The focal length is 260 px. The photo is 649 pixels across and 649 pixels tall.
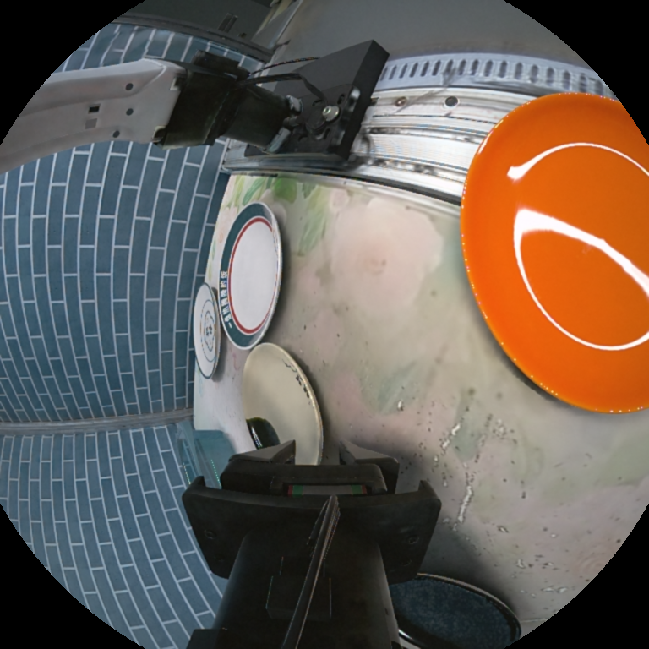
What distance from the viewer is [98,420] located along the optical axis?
1.699 ft

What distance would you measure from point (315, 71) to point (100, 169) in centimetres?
43.1

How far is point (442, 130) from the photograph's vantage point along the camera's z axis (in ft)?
0.405

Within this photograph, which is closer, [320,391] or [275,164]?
[320,391]

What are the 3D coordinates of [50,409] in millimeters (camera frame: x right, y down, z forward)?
(-786, 243, 394)

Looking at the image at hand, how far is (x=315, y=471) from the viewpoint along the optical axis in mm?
97

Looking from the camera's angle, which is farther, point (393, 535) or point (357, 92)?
point (357, 92)

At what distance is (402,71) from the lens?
0.131m

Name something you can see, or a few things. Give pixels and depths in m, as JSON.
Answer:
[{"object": "plate", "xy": [243, 285], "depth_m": 0.321}]

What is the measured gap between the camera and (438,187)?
131mm

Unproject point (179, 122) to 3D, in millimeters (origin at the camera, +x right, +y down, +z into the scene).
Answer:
(-109, -153, 127)

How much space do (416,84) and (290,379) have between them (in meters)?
0.287

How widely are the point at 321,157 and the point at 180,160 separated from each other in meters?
0.380

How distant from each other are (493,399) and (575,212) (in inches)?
4.19

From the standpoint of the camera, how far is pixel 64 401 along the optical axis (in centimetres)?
42.4

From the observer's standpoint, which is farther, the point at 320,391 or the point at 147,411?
the point at 147,411

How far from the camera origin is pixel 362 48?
12.9 centimetres

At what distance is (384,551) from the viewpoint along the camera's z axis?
7.5 cm
